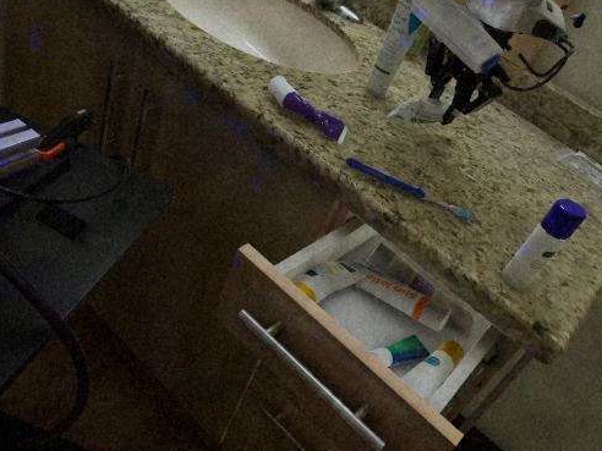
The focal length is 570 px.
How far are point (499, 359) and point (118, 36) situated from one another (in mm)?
786

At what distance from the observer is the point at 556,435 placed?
1328mm

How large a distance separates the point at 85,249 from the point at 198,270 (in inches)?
15.54

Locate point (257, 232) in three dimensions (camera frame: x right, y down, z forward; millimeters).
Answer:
(-69, 12, 914)

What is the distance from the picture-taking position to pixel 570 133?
106.5 cm

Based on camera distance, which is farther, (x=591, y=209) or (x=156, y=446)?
(x=156, y=446)

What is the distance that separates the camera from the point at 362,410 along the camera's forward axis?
22.83 inches

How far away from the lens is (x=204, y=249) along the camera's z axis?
1015 millimetres

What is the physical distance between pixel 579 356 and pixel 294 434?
0.647 m

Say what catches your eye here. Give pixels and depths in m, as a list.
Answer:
- drawer (273, 428): 1.071 m
- crumpled white toothpaste tube (420, 105): 0.835 m
- purple tube (332, 127): 0.812 m

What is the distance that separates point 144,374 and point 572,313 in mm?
1023

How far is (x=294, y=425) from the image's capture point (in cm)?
102.9

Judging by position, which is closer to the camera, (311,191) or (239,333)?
(239,333)

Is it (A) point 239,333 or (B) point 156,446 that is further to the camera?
(B) point 156,446

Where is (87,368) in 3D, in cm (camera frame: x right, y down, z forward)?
(-22.8, 15.3, 61.4)

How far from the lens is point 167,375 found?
1.252 meters

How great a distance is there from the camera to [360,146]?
816 mm

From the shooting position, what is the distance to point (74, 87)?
3.613 ft
